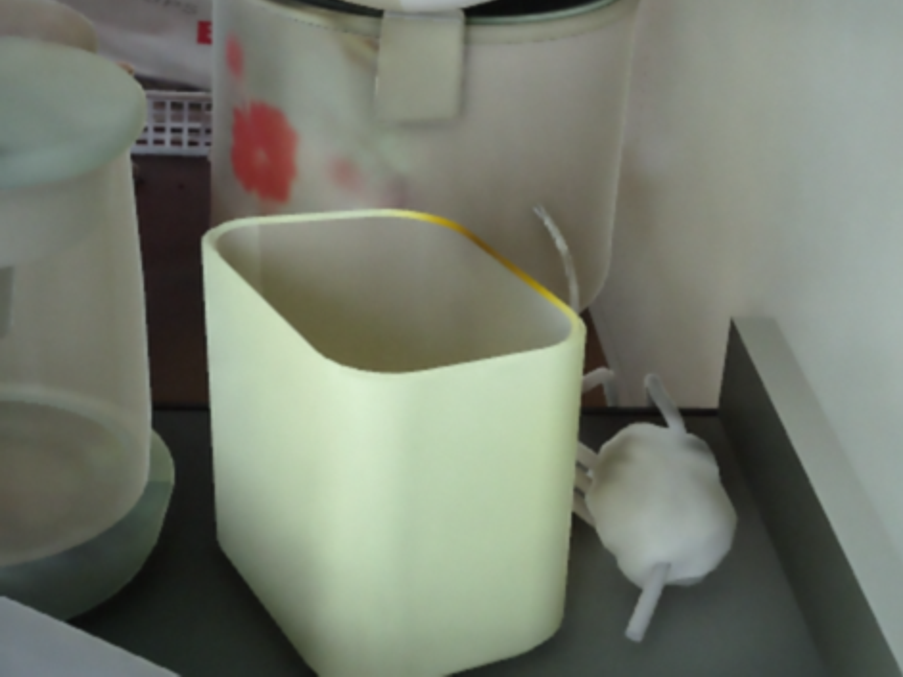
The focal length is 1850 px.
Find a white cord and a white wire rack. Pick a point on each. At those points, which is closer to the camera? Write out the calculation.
White cord: pixel (637, 476), depth: about 78.6 cm
White wire rack: pixel (150, 137), depth: about 136.3 cm
Comparison: 78.6 < 136.3
Answer: white cord
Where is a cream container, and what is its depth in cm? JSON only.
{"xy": [326, 503], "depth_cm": 67.2}
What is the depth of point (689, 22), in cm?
109.8
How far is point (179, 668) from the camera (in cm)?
70.9
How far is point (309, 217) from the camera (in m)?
0.76
